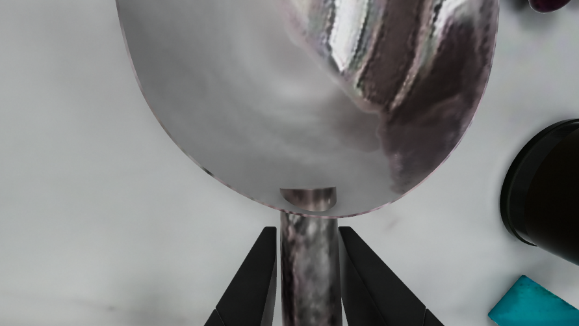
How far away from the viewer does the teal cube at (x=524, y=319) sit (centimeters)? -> 17.4
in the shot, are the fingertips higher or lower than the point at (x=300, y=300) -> higher
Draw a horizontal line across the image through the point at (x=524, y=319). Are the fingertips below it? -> no
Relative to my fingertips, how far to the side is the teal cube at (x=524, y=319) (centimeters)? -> 15.4 right
